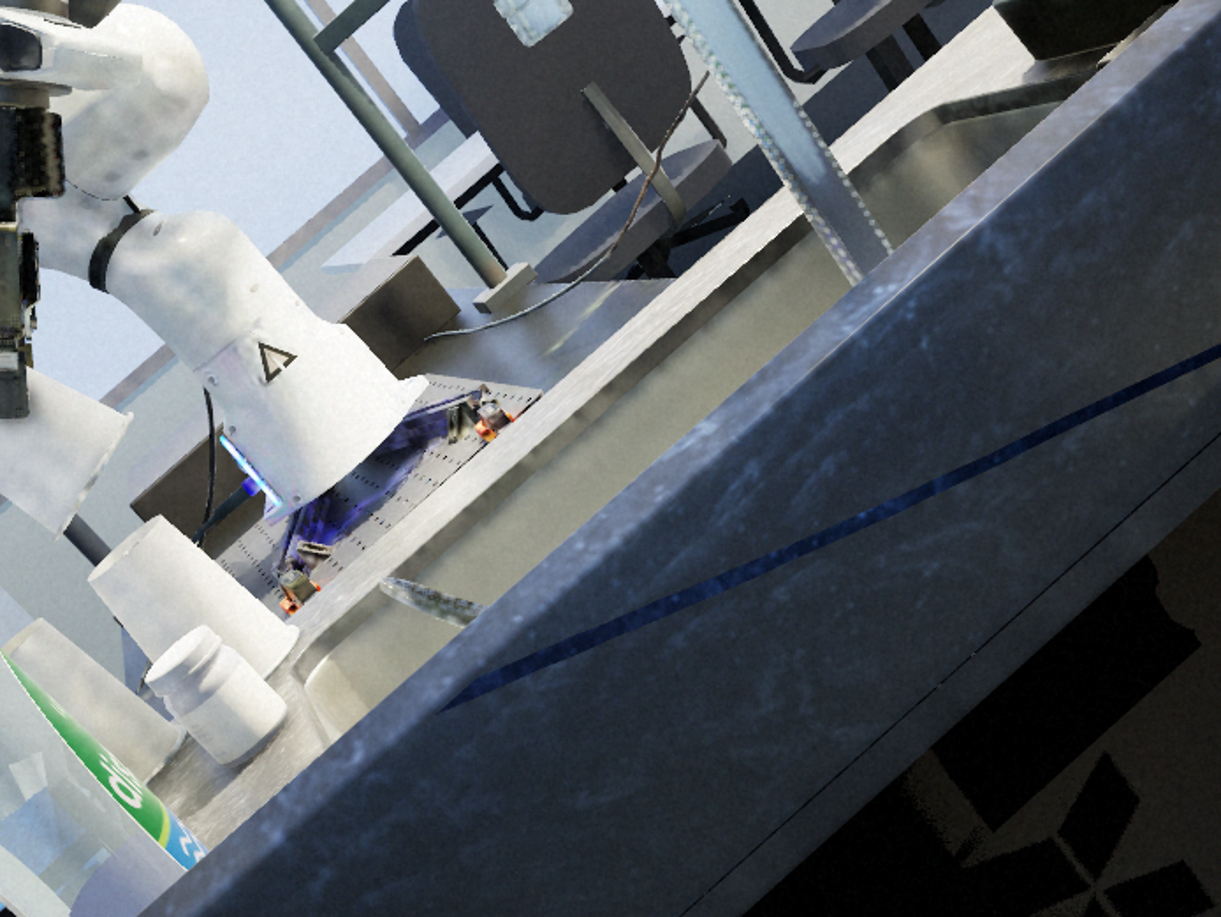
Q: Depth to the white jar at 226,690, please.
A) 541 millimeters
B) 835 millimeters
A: B)
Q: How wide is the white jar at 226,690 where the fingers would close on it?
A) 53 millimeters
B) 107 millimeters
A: A)
